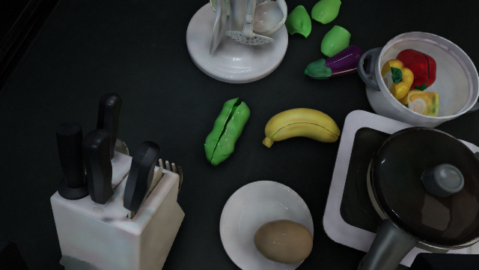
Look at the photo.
1. Can the hand, opened 10 centimeters, get around the toy egg at (272, 242)? True or false?
True.
2. Compute the norm of the vector from the lidded toy pan at (437, 211) to the toy egg at (272, 242). Report lengths in centimetres. Tell me briefly.
Just about 15.1 centimeters.
